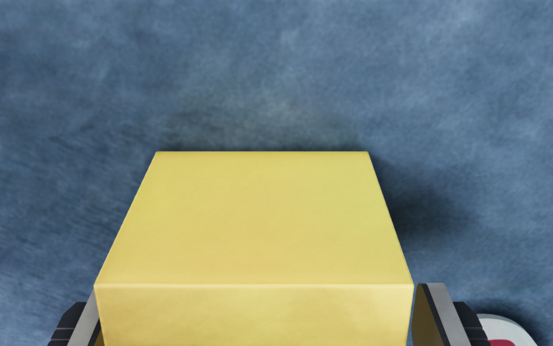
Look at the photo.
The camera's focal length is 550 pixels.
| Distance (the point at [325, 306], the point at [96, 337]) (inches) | 2.3 |
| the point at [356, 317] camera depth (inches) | 4.8 |
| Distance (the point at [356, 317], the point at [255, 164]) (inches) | 2.5 |
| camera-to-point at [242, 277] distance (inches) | 4.8 |
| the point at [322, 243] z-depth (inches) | 5.2 |
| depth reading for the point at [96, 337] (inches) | 5.4 |
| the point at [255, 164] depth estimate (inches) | 6.8 |
